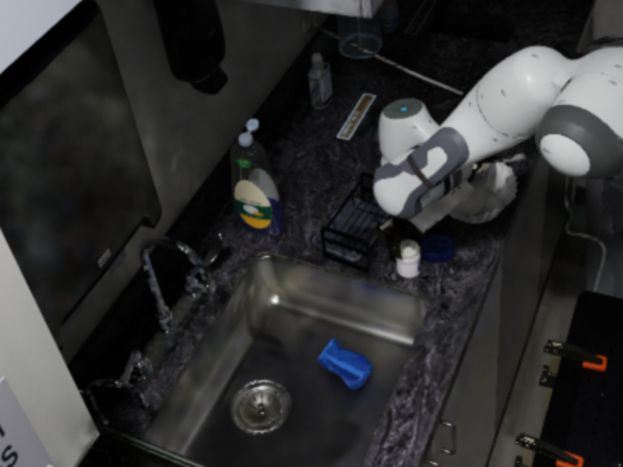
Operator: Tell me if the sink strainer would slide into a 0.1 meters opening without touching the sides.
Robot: yep
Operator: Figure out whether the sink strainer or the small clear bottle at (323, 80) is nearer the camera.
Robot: sink strainer
